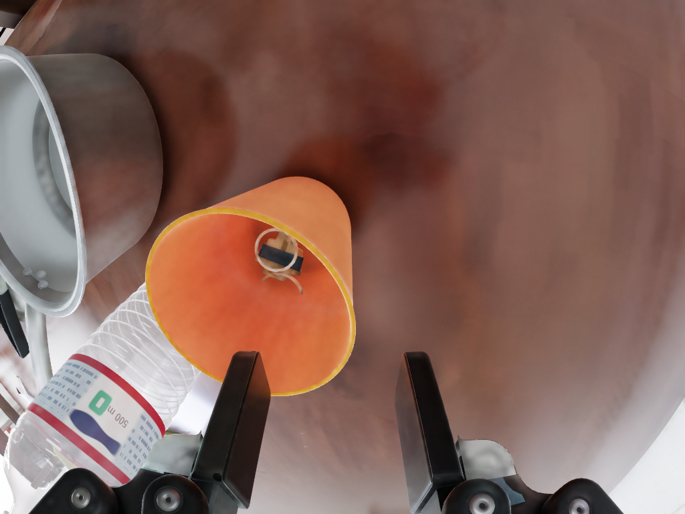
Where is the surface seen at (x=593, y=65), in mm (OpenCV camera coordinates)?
(129, -98, 112)

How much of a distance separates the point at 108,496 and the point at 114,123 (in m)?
0.149

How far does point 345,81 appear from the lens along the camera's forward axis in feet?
0.456

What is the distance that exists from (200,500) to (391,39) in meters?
0.172

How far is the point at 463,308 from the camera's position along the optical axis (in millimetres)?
189

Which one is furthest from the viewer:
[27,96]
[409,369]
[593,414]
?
[593,414]

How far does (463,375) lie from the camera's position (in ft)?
0.705

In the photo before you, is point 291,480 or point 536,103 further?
point 291,480

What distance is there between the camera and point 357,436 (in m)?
0.267

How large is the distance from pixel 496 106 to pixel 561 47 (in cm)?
5.1

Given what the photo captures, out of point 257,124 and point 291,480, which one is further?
point 291,480

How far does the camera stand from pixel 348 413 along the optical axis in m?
0.251

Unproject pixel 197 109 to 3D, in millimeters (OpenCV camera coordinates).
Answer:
(-79, -80, 153)

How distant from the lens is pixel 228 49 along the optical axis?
0.446 ft

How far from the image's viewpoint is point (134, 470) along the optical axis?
0.323ft

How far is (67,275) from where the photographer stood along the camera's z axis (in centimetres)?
16.3

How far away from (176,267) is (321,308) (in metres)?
0.069
